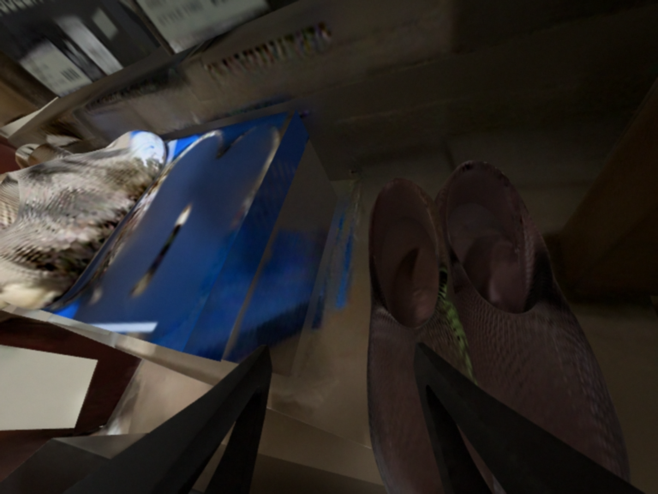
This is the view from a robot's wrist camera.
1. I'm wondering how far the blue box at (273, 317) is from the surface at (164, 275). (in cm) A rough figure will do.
10cm
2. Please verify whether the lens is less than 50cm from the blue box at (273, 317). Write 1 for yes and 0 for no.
1
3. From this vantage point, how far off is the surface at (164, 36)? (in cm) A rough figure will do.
22cm
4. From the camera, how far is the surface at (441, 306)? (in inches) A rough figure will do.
7in
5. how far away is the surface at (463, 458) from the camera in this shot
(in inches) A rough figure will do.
3in
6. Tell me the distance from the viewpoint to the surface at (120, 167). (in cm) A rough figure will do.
28cm
